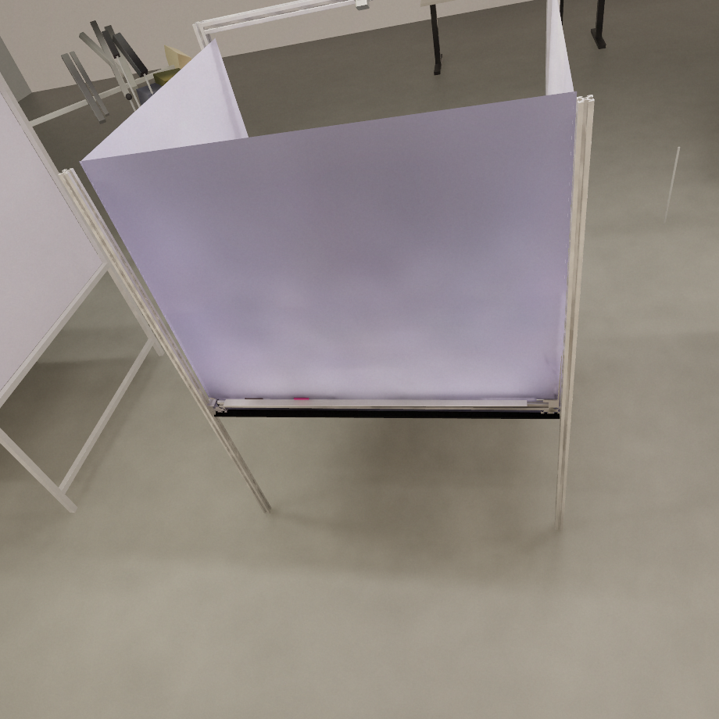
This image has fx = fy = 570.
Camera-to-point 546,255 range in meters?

about 1.43 m

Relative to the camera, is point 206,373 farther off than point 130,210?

yes

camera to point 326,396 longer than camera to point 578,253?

yes

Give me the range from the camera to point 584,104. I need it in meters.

about 1.12 m

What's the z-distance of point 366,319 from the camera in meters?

about 1.69 m

